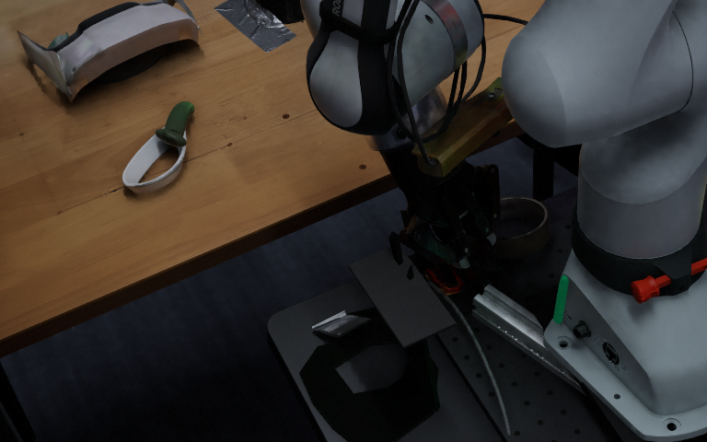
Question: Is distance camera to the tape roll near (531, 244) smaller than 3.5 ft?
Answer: no

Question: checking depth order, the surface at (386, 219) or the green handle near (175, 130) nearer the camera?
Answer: the green handle near (175, 130)

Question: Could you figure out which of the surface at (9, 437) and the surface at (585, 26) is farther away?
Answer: the surface at (9, 437)

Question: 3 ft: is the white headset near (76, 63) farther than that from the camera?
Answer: yes

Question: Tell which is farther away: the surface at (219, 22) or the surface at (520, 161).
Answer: the surface at (520, 161)

